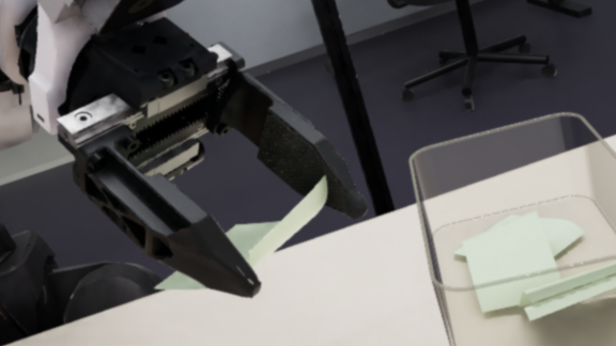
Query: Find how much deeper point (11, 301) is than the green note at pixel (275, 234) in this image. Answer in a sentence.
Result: Subtracting the depth of the green note at pixel (275, 234) from that of point (11, 301) gives 15.6 in.
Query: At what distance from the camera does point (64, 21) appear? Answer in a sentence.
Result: The distance from the camera to point (64, 21) is 9.6 in.
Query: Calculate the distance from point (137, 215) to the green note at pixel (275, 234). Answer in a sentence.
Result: The segment joining point (137, 215) and the green note at pixel (275, 234) has a length of 1.8 in.
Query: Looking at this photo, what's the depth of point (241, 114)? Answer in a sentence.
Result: The camera sees point (241, 114) at a depth of 11.4 in.
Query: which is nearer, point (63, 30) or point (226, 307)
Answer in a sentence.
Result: Of the two, point (63, 30) and point (226, 307), the one nearest the camera is point (63, 30).
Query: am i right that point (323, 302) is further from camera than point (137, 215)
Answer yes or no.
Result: Yes
